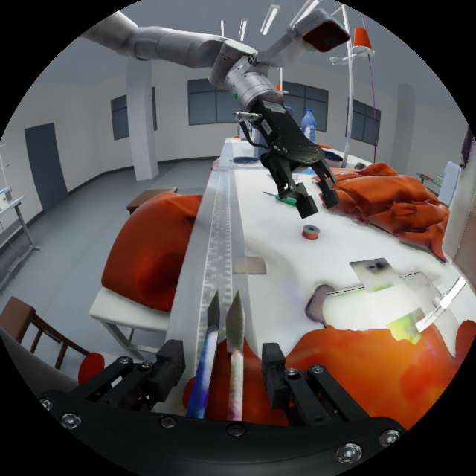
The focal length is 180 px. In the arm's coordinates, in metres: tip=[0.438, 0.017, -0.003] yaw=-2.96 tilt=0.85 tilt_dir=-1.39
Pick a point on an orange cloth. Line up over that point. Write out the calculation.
Orange cloth: pixel (437, 222)
Going straight down, the gripper lands at: (223, 367)
Error right in the image ≈ 0.386 m
Error up in the image ≈ 0.141 m
Image right, in the arm's axes = (cos(yaw), sin(yaw)) = (cos(-2.96), sin(-2.96)) = (-0.984, -0.181)
Image up, in the arm's axes = (-sin(yaw), cos(yaw)) = (0.181, -0.984)
Move = error right × image right + error up × image up = 0.386 × (-0.984, -0.181) + 0.141 × (0.181, -0.984) = (-0.354, -0.209) m
Goal = tip + move = (0.438, 0.017) + (-0.354, -0.209) = (0.084, -0.192) m
Length of the move = √((-0.354)² + (-0.209)²) = 0.411 m
Lined up already (within 0.02 m)? 0.411 ≥ 0.02, so no
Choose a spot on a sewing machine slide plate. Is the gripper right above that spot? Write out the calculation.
Sewing machine slide plate: pixel (383, 274)
Going straight down, the gripper lands at: (223, 367)
Error right in the image ≈ 0.164 m
Error up in the image ≈ 0.070 m
Image right, in the arm's axes = (cos(yaw), sin(yaw)) = (cos(-2.96), sin(-2.96)) = (-0.984, -0.181)
Image up, in the arm's axes = (-sin(yaw), cos(yaw)) = (0.181, -0.984)
Move = error right × image right + error up × image up = 0.164 × (-0.984, -0.181) + 0.070 × (0.181, -0.984) = (-0.149, -0.099) m
Goal = tip + move = (0.438, 0.017) + (-0.149, -0.099) = (0.289, -0.082) m
Length of the move = √((-0.149)² + (-0.099)²) = 0.179 m
Lined up (within 0.02 m)? 0.179 ≥ 0.02, so no
